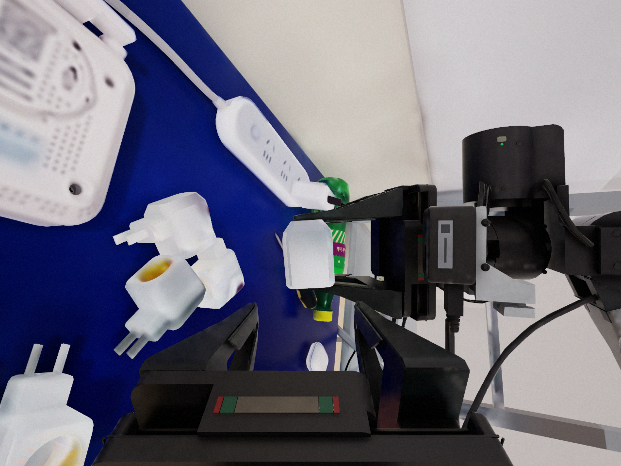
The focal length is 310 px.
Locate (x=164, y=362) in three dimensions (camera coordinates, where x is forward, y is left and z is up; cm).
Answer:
(9.9, 4.6, -4.1)

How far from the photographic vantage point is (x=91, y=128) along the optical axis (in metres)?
0.181

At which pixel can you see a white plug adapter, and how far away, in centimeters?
(178,292), 24.0 centimeters

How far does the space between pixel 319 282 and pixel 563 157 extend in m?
0.214

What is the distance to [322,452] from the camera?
7.4cm

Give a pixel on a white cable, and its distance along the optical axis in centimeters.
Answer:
[126, 14], 23.5 centimeters

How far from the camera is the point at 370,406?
8.6cm

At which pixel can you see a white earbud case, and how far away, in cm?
(317, 352), 51.5 cm

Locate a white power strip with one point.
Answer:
(265, 148)

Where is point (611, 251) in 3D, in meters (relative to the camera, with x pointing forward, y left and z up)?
(0.209, -0.200, -0.012)

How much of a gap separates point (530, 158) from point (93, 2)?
0.320m

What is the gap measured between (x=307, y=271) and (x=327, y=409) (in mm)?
133

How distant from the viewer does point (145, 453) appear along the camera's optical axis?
74 mm

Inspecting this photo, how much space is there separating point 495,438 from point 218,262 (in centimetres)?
24.7

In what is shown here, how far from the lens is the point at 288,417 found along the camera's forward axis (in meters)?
0.081

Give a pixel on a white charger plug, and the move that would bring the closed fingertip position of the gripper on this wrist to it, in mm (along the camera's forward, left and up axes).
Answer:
(315,197), offset (227, -8, 92)

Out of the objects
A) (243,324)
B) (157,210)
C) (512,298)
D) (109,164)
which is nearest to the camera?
(243,324)

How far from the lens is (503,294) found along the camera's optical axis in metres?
0.167

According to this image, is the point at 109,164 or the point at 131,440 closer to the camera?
the point at 131,440

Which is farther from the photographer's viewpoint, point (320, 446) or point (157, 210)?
point (157, 210)

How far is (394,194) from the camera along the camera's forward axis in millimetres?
223

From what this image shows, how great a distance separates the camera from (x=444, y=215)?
0.164 meters
